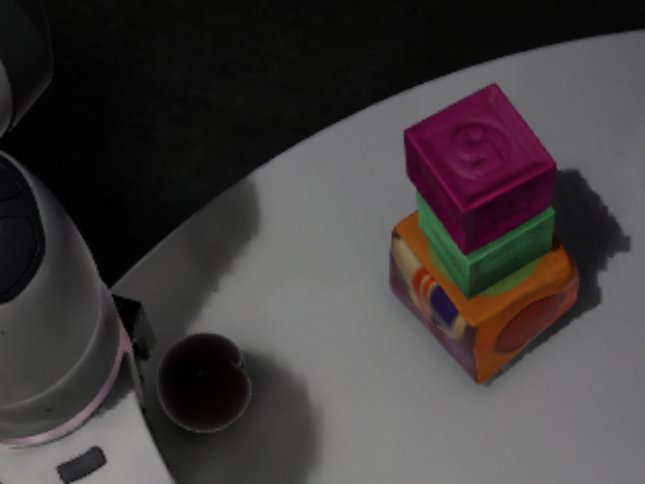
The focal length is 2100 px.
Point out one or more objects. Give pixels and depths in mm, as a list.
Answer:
- multicolored cube (520, 295): 1125 mm
- magenta block (489, 180): 1041 mm
- dark red toy plum (200, 367): 1147 mm

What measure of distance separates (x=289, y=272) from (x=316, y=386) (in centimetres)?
7.1

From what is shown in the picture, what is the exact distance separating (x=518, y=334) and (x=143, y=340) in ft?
0.723

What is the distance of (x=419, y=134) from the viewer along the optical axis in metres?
1.050

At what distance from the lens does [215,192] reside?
2052mm

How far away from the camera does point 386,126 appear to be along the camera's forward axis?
1254mm

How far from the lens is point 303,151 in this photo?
49.24 inches

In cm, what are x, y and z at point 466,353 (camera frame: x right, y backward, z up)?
(7.9, -115.1, -6.1)

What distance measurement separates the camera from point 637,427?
1.175 m

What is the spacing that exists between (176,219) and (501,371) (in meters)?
0.891

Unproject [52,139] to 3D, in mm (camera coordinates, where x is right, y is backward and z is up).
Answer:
(-264, -2083, 101)

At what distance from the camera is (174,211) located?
80.58 inches

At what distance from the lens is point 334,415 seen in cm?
118.7

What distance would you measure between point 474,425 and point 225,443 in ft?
0.460

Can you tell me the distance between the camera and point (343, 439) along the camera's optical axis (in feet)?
3.875
